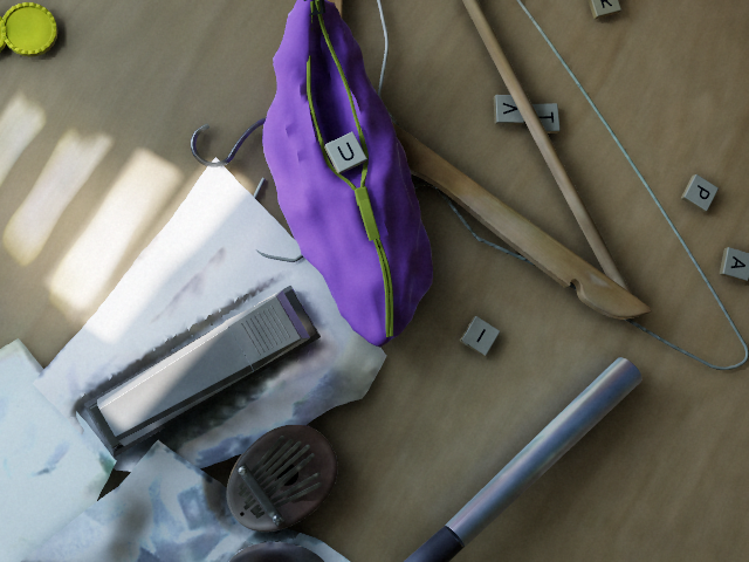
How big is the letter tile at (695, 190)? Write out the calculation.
Real size ≈ 2.0 cm
Edge pixels: (687, 186), (712, 200)
Size in the image = √((712 − 687)² + (200 − 186)²) = 29 px
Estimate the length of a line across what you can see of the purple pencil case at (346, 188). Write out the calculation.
Real size ≈ 18.9 cm
Edge pixels: (283, 36), (404, 328)
Size in the image = √((404 − 283)² + (328 − 36)²) = 316 px
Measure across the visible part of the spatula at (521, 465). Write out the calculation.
Real size ≈ 1.9 cm
Edge pixels: (514, 457), (535, 480)
Size in the image = √((535 − 514)² + (480 − 457)²) = 31 px
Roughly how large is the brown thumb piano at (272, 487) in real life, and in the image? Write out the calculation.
Real size ≈ 7.0 cm
Edge pixels: (238, 522), (323, 436)
Size in the image = √((323 − 238)² + (522 − 436)²) = 121 px
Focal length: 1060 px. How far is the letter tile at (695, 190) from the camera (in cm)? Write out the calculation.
Depth = focal length × real size / size in the image = 1060 × 2.0 / 29 = 73.1 cm
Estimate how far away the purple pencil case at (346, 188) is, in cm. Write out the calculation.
Depth = focal length × real size / size in the image = 1060 × 18.9 / 316 = 63.4 cm
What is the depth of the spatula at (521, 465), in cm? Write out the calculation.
Depth = focal length × real size / size in the image = 1060 × 1.9 / 31 = 65.0 cm
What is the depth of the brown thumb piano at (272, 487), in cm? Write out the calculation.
Depth = focal length × real size / size in the image = 1060 × 7.0 / 121 = 61.3 cm
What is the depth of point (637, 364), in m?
0.699
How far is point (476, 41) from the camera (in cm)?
70.9
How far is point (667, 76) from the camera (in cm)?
72.9
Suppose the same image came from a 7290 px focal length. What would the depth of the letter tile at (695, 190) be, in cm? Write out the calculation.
Depth = focal length × real size / size in the image = 7290 × 2.0 / 29 = 502.8 cm
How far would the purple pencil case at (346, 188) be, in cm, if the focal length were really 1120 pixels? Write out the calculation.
Depth = focal length × real size / size in the image = 1120 × 18.9 / 316 = 67.0 cm
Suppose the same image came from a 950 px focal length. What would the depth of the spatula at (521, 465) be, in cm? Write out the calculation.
Depth = focal length × real size / size in the image = 950 × 1.9 / 31 = 58.2 cm
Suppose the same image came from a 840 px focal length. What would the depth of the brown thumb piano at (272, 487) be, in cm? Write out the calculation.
Depth = focal length × real size / size in the image = 840 × 7.0 / 121 = 48.6 cm
